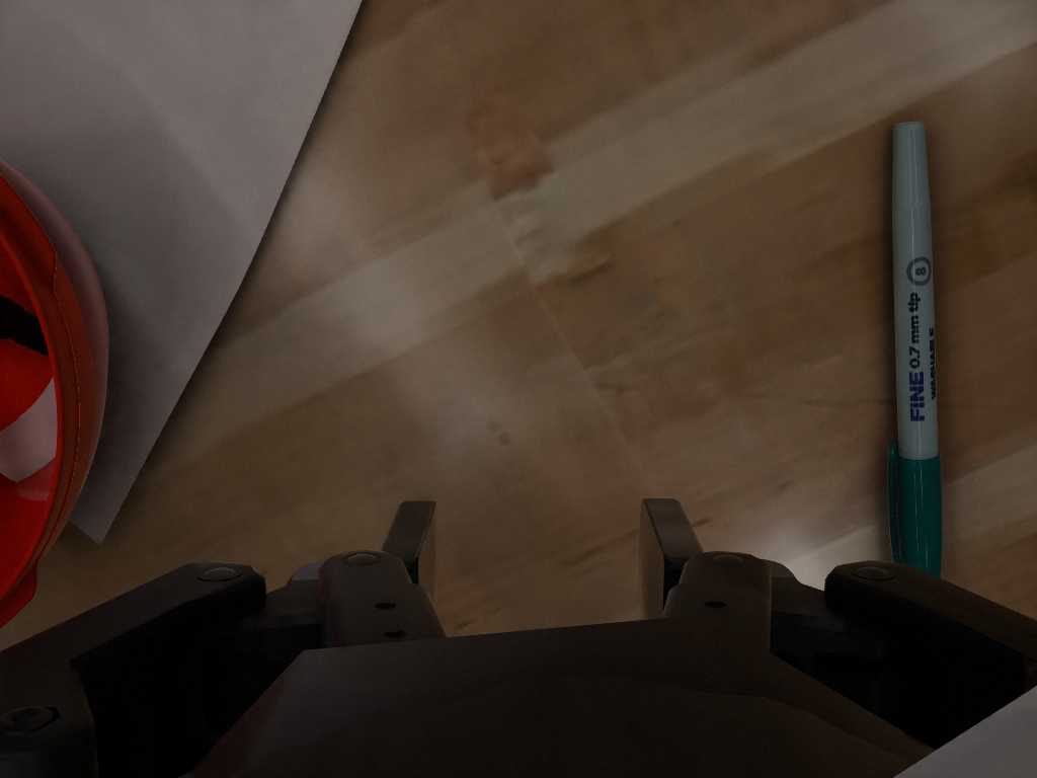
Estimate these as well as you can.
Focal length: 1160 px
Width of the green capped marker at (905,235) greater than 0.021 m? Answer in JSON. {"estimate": false}
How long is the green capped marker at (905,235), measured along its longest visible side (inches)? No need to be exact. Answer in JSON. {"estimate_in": 4}
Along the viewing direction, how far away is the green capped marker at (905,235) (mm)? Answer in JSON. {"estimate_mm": 309}
